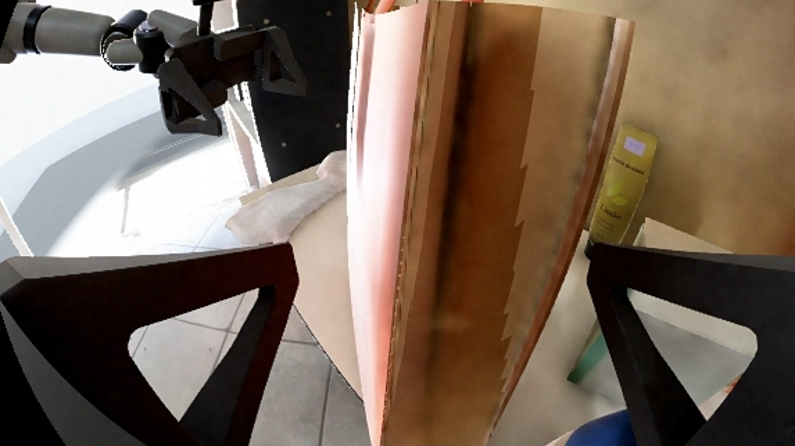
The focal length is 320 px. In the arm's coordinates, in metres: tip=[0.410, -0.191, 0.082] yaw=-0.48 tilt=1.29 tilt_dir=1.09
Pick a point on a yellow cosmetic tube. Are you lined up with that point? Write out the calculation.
Yellow cosmetic tube: pixel (623, 187)
Where the gripper would land if it went straight down: (442, 419)
Offset right in the picture ≈ 0.161 m
Offset up in the picture ≈ 0.150 m
Picture right, in the arm's axes = (cos(yaw), sin(yaw)) = (cos(-0.48), sin(-0.48)) = (0.887, -0.462)
Picture up, in the arm's axes = (-sin(yaw), cos(yaw)) = (0.462, 0.887)
Move = offset right · picture right + offset up · picture up = 0.161 · (0.887, -0.462) + 0.150 · (0.462, 0.887) = (0.212, 0.059) m
Target = tip + move = (0.410, -0.191) + (0.212, 0.059) = (0.622, -0.132) m
Length of the move = √(0.212² + 0.059²) = 0.220 m
Lined up (within 0.02 m)? 0.220 ≥ 0.02, so no
